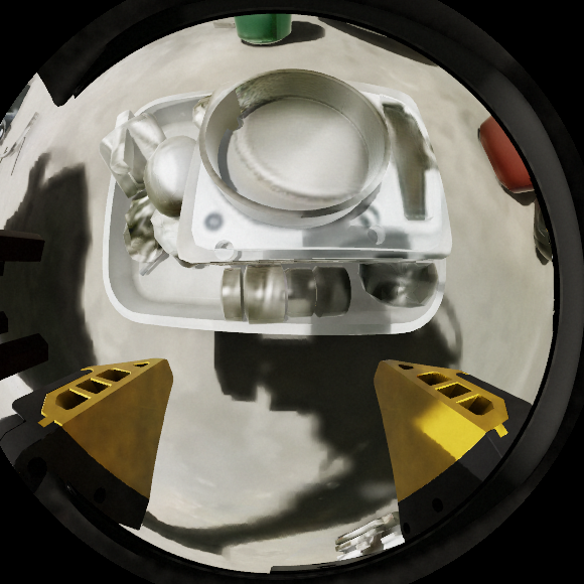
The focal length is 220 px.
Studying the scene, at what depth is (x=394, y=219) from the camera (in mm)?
87

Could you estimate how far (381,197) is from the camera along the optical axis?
8.6 centimetres

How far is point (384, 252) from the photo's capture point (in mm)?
96

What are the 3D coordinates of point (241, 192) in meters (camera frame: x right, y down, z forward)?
(-0.021, -0.041, 0.084)

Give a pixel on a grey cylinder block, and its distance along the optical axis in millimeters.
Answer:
(290,175), 84 millimeters

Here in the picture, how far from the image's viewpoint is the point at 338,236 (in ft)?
0.285

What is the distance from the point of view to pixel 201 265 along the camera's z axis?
0.532 ft

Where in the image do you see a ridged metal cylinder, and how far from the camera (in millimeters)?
(306, 295), 128 millimeters

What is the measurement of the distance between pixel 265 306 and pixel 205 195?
0.066m

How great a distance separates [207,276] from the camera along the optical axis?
0.535 feet

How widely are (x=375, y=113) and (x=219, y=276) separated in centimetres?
14.6

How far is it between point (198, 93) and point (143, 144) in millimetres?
70

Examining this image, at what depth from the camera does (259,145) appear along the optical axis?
82 millimetres

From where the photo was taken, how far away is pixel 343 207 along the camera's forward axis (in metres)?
0.068

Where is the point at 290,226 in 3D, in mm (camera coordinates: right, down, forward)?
(0, -25, 81)

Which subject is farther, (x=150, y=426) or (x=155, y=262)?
(x=155, y=262)

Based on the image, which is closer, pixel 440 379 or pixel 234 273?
pixel 440 379

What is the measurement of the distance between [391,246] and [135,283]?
0.189 metres
